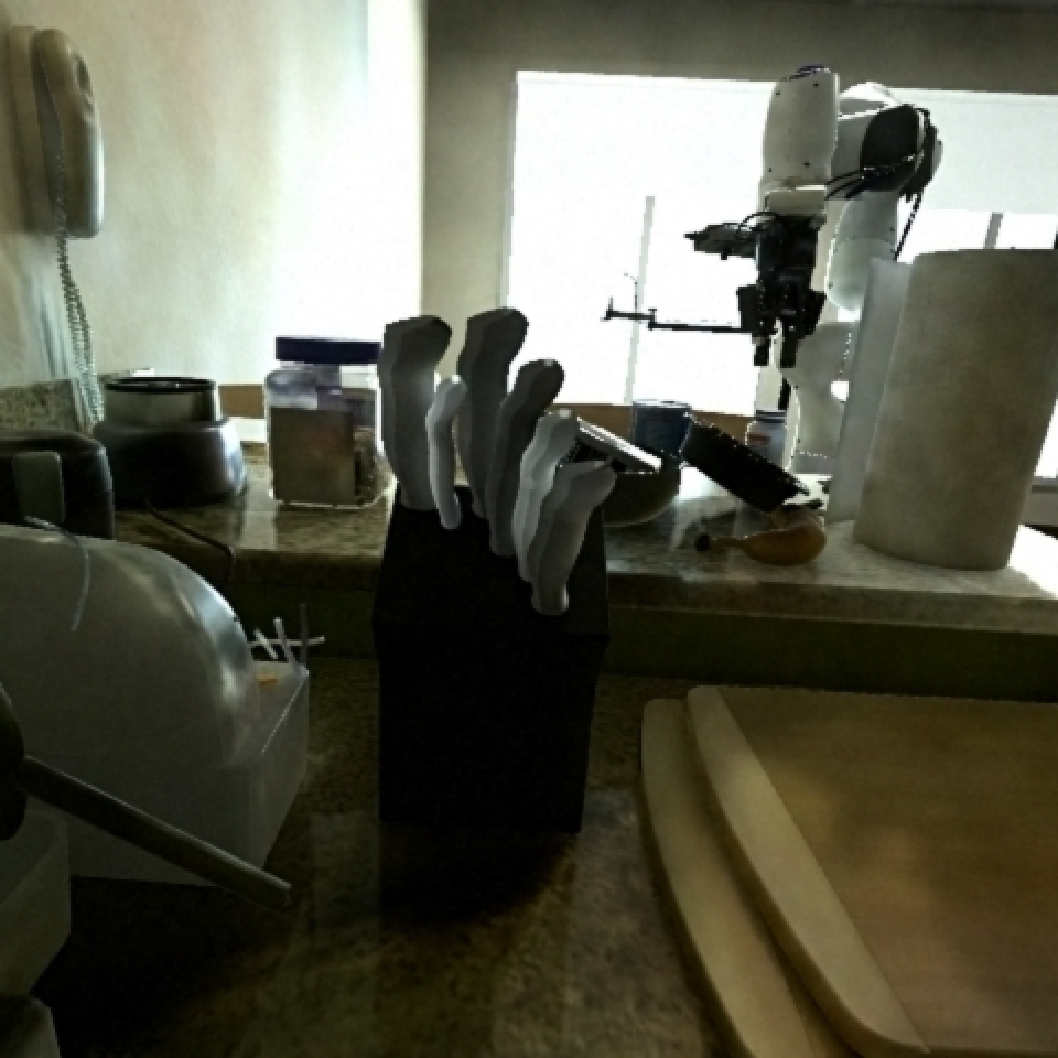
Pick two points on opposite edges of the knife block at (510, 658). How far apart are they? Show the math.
Real span ≈ 12.9 cm
Edges: (377, 650), (601, 664)
Span in the image = √((601 − 377)² + (664 − 650)²) = 224 px
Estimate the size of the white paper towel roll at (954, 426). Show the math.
Real span ≈ 28.0 cm
Edges: (929, 566), (987, 249)
Span in the image = √((987 − 929)² + (566 − 249)²) = 322 px
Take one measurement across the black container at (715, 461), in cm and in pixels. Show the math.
Real span ≈ 12.1 cm
Edges: (687, 435), (786, 501)
Span in the image = √((786 − 687)² + (501 − 435)²) = 119 px
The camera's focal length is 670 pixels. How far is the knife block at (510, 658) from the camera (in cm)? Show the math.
Distance = focal length × real span ÷ span in the image = 670 × 12.9 ÷ 224 = 38.6 cm
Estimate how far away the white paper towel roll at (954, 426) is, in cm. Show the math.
Distance = focal length × real span ÷ span in the image = 670 × 28.0 ÷ 322 = 58.3 cm
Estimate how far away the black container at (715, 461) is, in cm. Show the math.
Distance = focal length × real span ÷ span in the image = 670 × 12.1 ÷ 119 = 68.1 cm
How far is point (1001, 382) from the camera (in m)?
0.58
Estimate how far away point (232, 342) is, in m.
1.35
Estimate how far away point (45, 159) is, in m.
0.76
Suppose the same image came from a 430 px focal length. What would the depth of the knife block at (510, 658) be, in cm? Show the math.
Distance = focal length × real span ÷ span in the image = 430 × 12.9 ÷ 224 = 24.8 cm
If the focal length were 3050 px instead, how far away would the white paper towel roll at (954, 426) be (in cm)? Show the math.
Distance = focal length × real span ÷ span in the image = 3050 × 28.0 ÷ 322 = 265.2 cm
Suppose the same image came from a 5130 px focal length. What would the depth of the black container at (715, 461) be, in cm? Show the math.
Distance = focal length × real span ÷ span in the image = 5130 × 12.1 ÷ 119 = 521.6 cm
